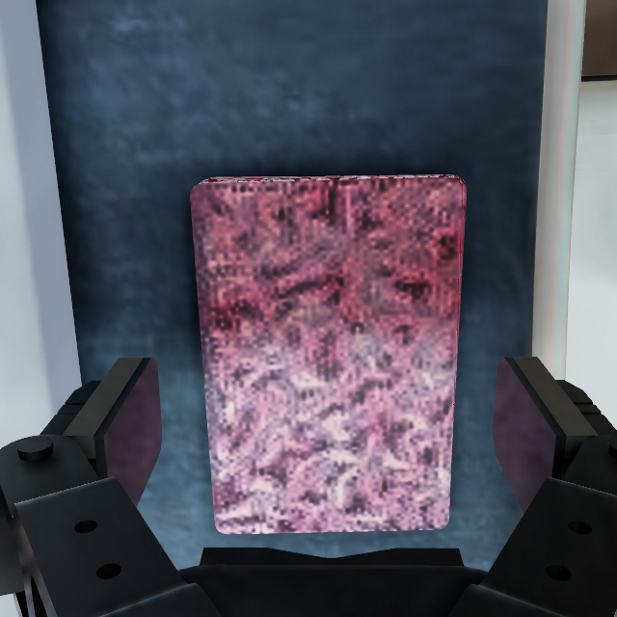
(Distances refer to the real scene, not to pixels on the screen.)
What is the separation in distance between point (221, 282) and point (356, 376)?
0.125 ft

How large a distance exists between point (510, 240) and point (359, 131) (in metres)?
0.042

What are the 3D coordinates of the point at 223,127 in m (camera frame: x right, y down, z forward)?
(-0.019, -0.039, 0.160)

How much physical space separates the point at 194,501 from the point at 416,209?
0.305ft

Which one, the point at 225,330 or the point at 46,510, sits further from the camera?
the point at 225,330

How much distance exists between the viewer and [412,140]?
16.0 centimetres

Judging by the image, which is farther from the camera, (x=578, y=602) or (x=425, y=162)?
(x=425, y=162)

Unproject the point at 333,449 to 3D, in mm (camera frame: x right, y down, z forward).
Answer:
(6, 34, 177)

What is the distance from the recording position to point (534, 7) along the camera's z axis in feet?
0.499

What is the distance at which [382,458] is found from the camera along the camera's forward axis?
0.178 metres

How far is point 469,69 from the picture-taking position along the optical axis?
0.512ft

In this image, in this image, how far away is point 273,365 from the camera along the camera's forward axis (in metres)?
0.170

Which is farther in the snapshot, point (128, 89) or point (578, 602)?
point (128, 89)

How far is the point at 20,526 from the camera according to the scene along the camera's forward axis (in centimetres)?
8.5

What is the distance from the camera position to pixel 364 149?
16.1cm

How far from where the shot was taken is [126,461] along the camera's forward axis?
5.07 inches

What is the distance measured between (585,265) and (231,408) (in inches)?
16.76
